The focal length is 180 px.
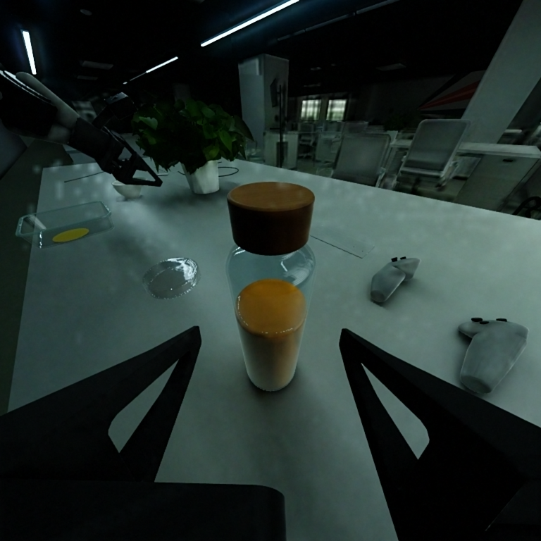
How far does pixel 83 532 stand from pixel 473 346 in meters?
0.359

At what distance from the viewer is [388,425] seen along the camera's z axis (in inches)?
3.12

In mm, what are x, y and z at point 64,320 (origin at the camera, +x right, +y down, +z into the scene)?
(-344, 84, 295)

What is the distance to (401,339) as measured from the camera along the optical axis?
0.269m

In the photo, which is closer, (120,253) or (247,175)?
(120,253)

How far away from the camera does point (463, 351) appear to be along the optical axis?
25.4cm

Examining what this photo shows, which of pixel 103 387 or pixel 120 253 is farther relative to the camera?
pixel 120 253

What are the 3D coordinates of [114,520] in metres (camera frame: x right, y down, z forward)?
(-0.025, 0.041, 0.029)

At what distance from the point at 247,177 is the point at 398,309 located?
3.310ft

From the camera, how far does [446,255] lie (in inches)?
17.16

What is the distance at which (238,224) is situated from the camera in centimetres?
9.1

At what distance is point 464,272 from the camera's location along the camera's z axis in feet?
1.271

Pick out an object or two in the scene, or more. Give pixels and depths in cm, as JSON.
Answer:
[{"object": "green plant", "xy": [187, 143], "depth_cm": 58.1}, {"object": "clear petri dish", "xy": [177, 281], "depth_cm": 33.4}, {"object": "wooden bottle cap", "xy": [275, 215], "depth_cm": 8.1}, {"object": "handheld controller", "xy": [509, 343], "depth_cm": 21.6}, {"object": "clear glass container", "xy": [94, 223], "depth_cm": 49.4}]

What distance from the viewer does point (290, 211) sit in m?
0.082

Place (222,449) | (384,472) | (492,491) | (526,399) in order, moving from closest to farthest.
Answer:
(492,491)
(384,472)
(222,449)
(526,399)

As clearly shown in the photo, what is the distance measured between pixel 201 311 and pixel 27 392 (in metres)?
0.214

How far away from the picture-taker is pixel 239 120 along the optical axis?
0.715 metres

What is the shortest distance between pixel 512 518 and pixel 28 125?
53.6cm
